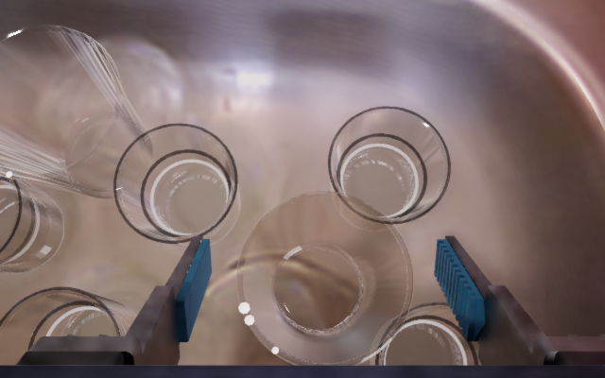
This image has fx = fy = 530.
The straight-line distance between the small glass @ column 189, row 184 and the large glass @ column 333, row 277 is 95 mm.
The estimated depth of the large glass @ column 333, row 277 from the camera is 287 mm.
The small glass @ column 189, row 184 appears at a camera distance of 298 mm.
